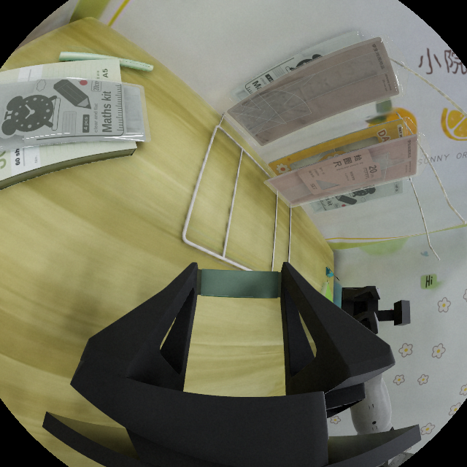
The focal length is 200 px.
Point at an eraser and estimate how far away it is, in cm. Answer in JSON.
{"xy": [232, 280], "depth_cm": 11.0}
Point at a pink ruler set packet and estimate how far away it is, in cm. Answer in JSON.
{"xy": [292, 188], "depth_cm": 27.1}
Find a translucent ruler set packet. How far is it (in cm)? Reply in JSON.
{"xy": [266, 117], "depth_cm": 22.4}
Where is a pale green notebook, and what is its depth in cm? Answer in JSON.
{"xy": [28, 166], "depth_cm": 8.7}
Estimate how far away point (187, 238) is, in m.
0.22
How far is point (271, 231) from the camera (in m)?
0.37
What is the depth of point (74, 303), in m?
0.12
